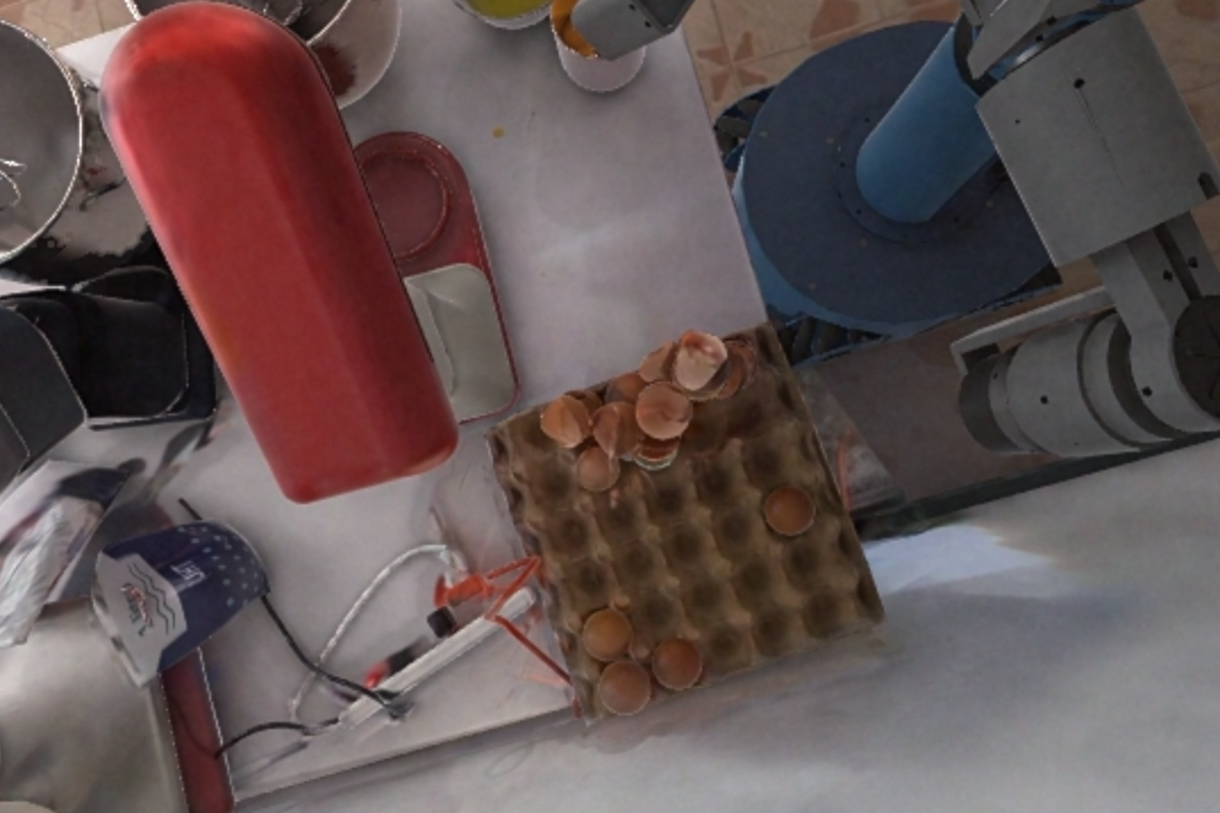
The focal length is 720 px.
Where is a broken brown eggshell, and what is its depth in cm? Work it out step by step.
Pixel: (689, 371)
Edge pixels: (695, 399), (708, 334)
Size in pixels = √((708 - 695)² + (399 - 334)²) = 66 px
Physical size ≈ 5.7 cm
Depth = focal length · physical size / size in pixels = 720 · 5.7 / 66 = 62.2 cm
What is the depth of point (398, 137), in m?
0.735
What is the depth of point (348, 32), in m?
0.621
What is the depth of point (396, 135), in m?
0.735
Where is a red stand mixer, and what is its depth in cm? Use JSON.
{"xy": [312, 237], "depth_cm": 39.5}
